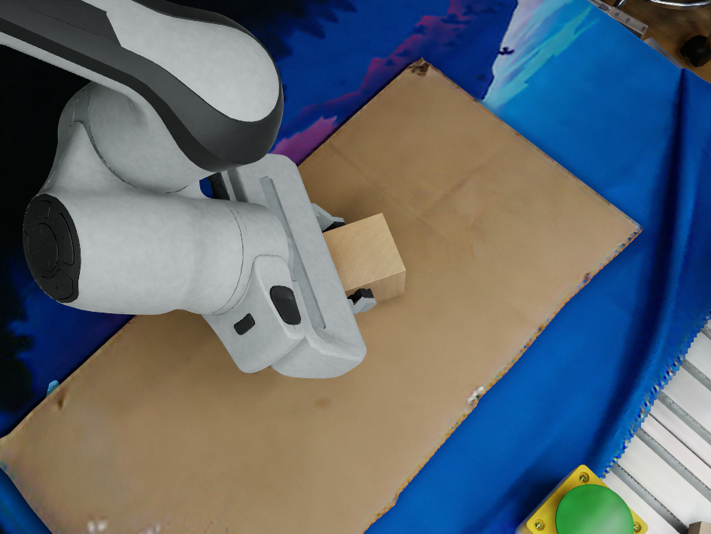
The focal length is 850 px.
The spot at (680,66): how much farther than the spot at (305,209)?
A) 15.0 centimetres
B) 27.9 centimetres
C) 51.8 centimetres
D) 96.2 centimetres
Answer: B
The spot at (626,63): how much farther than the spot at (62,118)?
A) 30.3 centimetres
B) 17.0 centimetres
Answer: A
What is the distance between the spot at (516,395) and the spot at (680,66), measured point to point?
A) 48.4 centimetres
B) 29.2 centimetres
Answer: A
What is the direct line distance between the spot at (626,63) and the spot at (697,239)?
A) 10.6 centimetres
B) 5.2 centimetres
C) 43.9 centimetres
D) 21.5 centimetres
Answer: D
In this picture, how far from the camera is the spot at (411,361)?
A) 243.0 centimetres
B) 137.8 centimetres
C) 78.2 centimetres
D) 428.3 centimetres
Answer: C
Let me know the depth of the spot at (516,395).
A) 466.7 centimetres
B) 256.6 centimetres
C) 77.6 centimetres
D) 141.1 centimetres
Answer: C
